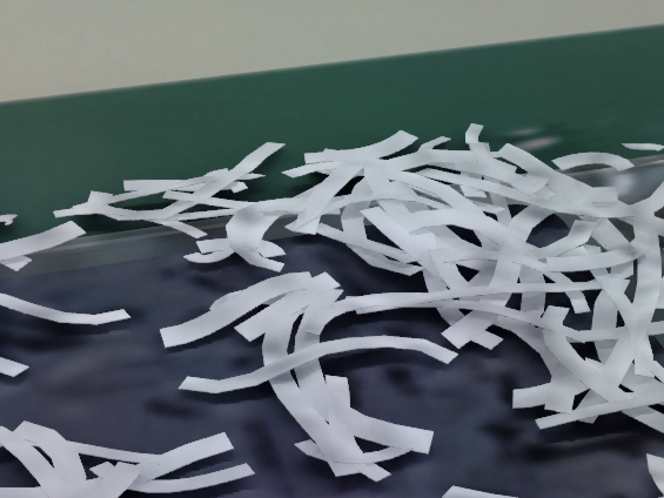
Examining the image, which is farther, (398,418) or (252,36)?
(252,36)

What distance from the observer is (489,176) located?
0.352 m

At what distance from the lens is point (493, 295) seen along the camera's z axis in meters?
0.313

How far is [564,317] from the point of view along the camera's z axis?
1.012 ft

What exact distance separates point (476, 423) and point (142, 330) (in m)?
0.069

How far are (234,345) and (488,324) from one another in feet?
0.161

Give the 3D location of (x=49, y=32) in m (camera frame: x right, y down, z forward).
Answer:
(-0.368, -0.283, 2.097)

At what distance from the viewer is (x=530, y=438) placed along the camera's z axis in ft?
0.936

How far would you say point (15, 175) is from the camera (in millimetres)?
367

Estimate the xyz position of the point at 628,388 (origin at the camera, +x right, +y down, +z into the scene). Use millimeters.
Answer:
(55, 26, 295)

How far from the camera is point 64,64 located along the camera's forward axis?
2020 mm

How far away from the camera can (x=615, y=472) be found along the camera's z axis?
0.278 meters

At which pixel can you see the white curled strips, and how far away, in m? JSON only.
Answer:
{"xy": [394, 206], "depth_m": 0.341}

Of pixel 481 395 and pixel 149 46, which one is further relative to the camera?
pixel 149 46

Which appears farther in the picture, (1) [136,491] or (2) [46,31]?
(2) [46,31]

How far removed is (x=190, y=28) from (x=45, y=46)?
0.627 ft

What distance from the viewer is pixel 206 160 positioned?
0.374m

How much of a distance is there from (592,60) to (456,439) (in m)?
0.166
